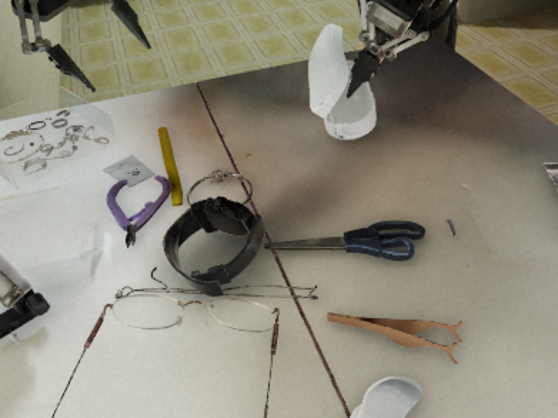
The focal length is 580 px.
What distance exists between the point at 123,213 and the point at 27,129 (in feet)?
0.788

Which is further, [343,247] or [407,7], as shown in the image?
[407,7]

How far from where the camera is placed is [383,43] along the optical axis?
635 millimetres

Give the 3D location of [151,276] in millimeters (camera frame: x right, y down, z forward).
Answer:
(-108, 58, 509)

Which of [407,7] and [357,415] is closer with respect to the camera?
[357,415]

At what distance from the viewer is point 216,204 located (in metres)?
0.501

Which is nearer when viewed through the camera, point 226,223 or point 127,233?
point 226,223

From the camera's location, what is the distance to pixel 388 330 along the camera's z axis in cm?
41.9

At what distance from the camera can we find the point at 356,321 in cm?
43.4

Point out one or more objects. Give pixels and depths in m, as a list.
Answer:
- wire eyeglasses (157, 308): 0.446 m
- blue handled scissors (366, 241): 0.502 m
- clear tray (56, 151): 0.648 m
- white glasses case (334, 111): 0.701 m

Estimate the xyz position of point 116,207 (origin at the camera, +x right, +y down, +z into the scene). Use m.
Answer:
(-0.157, -0.001, 0.583)

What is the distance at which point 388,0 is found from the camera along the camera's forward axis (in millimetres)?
549

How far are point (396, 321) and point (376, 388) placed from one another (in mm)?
61

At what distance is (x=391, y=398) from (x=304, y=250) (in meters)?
0.173

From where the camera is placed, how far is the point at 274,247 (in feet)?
1.692

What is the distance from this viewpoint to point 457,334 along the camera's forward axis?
412mm

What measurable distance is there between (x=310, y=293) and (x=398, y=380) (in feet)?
0.373

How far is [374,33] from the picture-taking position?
2.053ft
